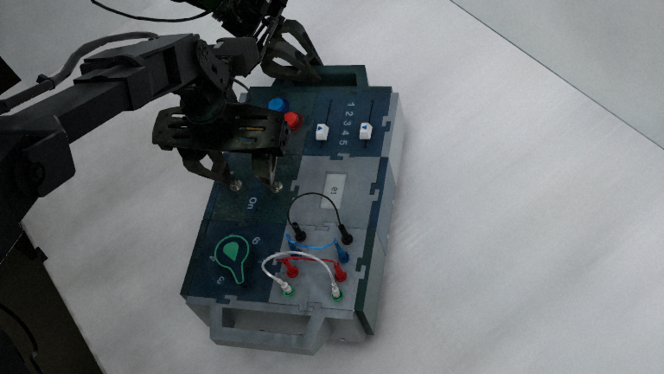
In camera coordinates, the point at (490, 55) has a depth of 39.1 inches.
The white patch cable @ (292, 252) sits 27.1 inches from the camera.
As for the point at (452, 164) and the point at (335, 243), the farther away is the point at (452, 164).
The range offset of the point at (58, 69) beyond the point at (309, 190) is 14.0 inches.
